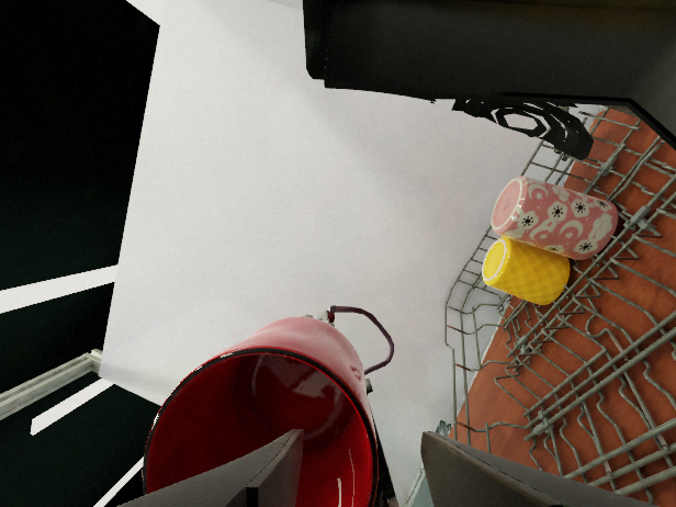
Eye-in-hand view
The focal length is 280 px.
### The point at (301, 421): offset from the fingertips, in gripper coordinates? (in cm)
left: 3.7, down: 5.3, forward: 5.3

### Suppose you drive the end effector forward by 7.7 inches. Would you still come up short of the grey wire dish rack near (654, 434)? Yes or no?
no

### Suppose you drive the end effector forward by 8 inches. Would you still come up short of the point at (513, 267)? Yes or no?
yes

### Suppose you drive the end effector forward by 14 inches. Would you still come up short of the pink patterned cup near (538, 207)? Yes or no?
no

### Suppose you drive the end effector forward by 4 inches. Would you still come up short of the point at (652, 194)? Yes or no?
yes

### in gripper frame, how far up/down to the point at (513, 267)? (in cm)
down: 3.1

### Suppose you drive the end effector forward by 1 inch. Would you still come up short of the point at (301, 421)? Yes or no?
yes

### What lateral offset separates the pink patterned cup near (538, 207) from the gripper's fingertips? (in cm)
right: 23.0

